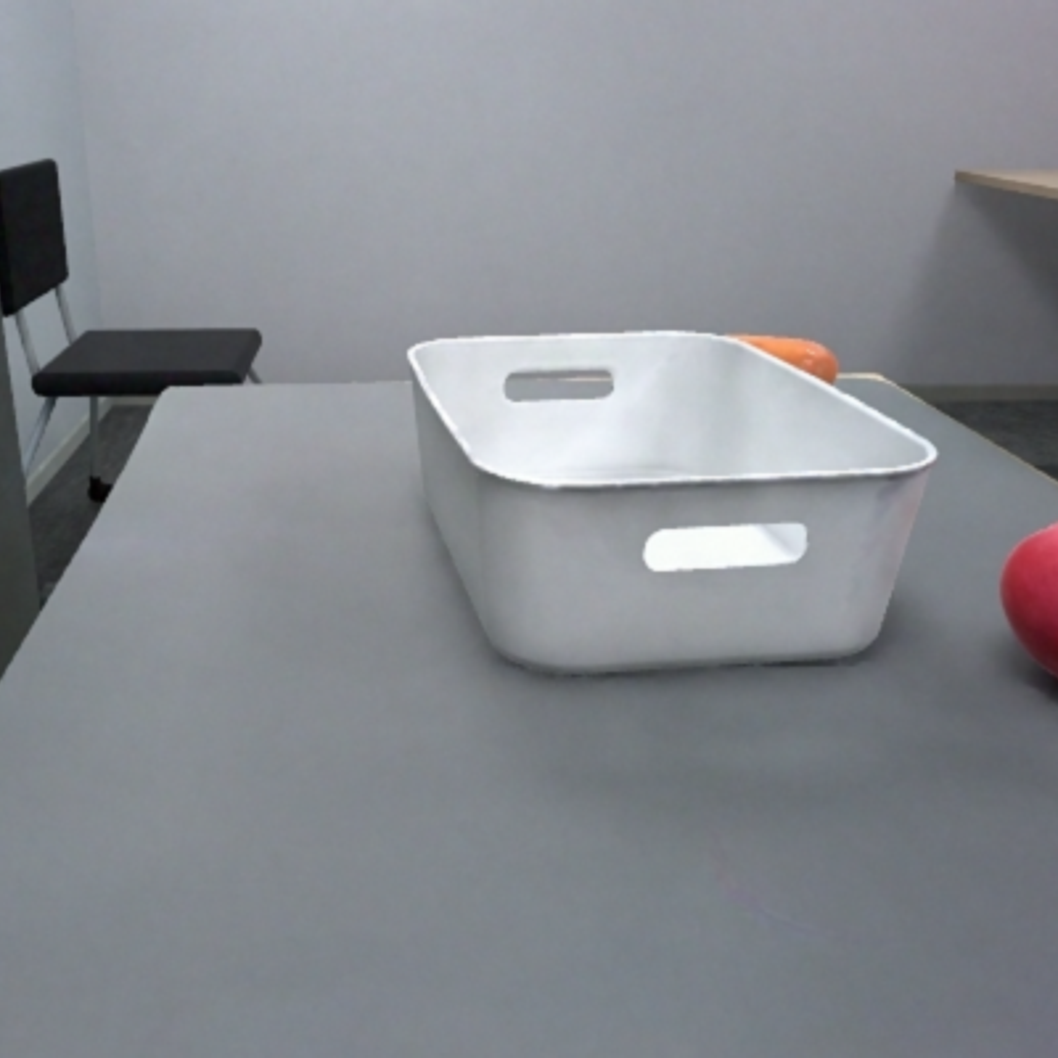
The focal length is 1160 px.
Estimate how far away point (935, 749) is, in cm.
44.9
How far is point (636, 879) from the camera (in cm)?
37.9
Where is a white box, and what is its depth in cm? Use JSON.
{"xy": [728, 551], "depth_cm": 63.0}
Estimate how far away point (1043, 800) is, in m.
0.42
